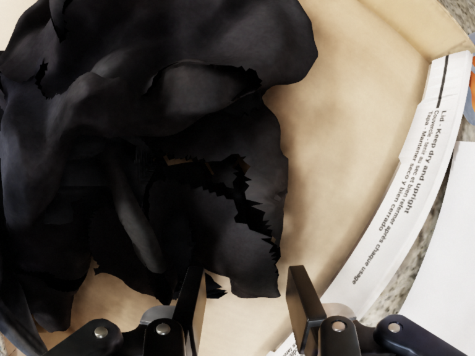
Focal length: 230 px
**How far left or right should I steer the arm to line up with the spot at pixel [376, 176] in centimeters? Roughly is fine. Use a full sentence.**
For the fingers to line up with the spot at pixel [376, 176], the hand should shift 8 centimetres to the right.

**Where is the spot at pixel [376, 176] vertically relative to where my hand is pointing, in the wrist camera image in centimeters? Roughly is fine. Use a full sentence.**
Relative to where the jaws point in the wrist view, the spot at pixel [376, 176] is 5 centimetres up.

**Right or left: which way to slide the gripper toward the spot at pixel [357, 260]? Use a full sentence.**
With the gripper as reference, the spot at pixel [357, 260] sits to the right.

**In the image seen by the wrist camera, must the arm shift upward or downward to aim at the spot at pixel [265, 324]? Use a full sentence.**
Seen from the hand camera, aiming at the spot at pixel [265, 324] calls for a shift down.

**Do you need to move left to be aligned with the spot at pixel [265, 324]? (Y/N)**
N

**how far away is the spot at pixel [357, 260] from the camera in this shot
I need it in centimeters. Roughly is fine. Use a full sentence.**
The spot at pixel [357, 260] has a depth from the camera of 11 centimetres.

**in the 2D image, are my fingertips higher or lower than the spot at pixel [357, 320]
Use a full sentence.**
In the 2D image, the fingertips appear higher than the spot at pixel [357, 320].

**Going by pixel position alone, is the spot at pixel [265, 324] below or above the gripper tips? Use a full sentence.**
The spot at pixel [265, 324] appears below the gripper tips in the 2D image.

